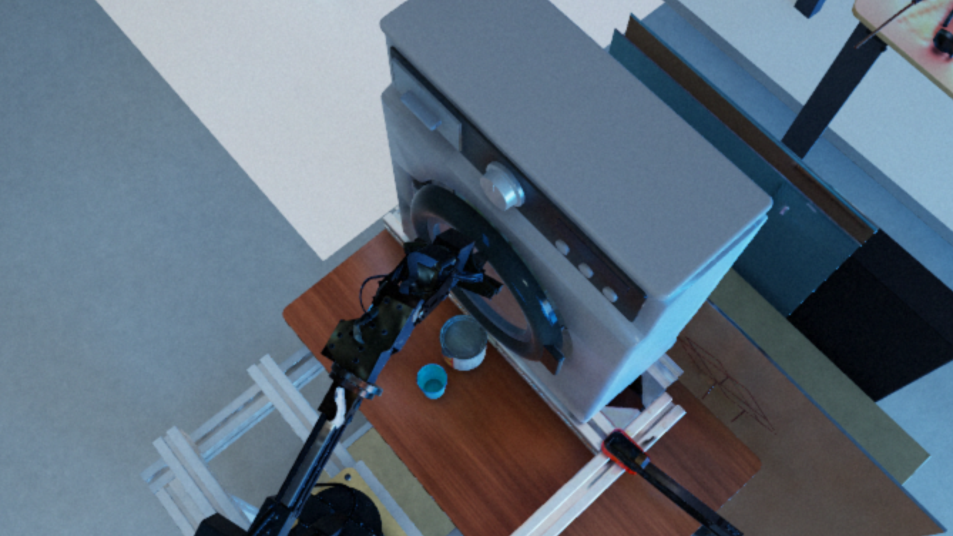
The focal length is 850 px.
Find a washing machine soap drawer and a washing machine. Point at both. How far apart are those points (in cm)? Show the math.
Washing machine soap drawer: at (428, 107), depth: about 84.5 cm
Washing machine: at (566, 126), depth: about 77.5 cm
Offset in the image plane: about 13.2 cm
Depth offset = 84.5 - 77.5 = 7.0 cm
Straight-line distance = sqrt(offset in the image plane^2 + depth offset^2) = sqrt(13.2^2 + 7.0^2) = 14.9 cm
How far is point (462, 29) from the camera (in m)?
0.814
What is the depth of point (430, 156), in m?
0.903
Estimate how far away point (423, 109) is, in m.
0.844
